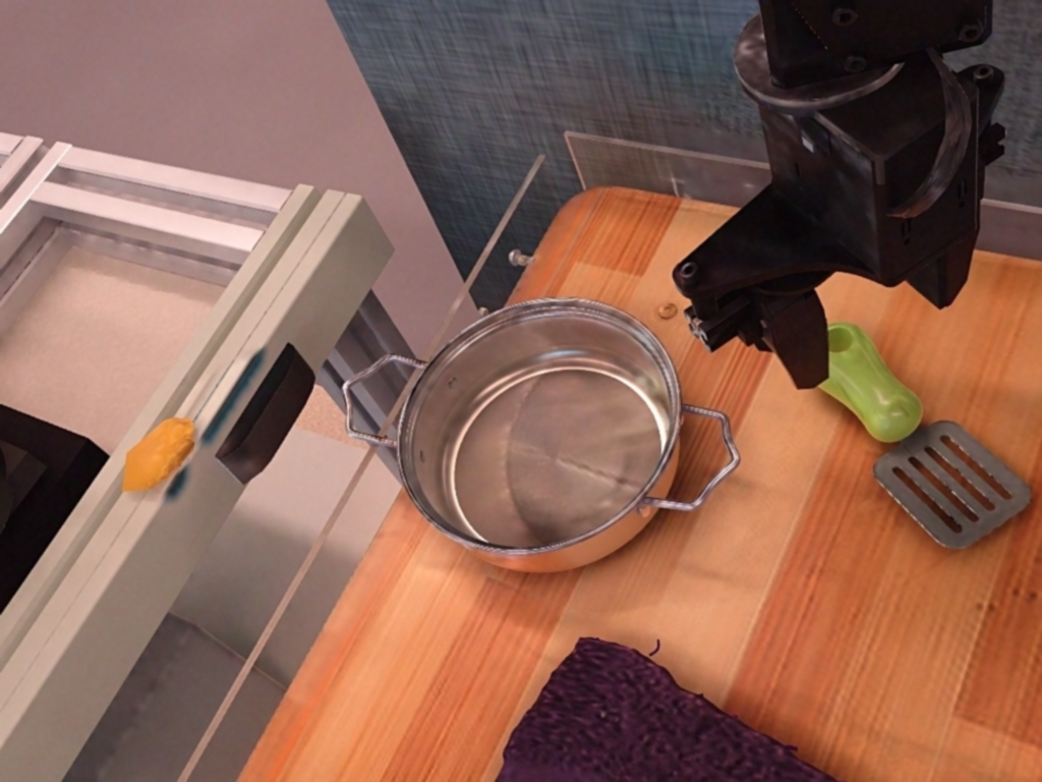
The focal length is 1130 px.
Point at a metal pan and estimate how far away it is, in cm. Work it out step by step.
Location: (581, 435)
Endpoints: (410, 498), (674, 365)
Size in the image = sqrt((674 - 410)^2 + (498 - 365)^2) = 296 px
Real size ≈ 9.8 cm
Distance from the camera = focal length * real size / size in the image = 1130 * 9.8 / 296 = 37.4 cm
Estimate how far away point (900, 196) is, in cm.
24.7
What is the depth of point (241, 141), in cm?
140.6
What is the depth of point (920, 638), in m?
0.327
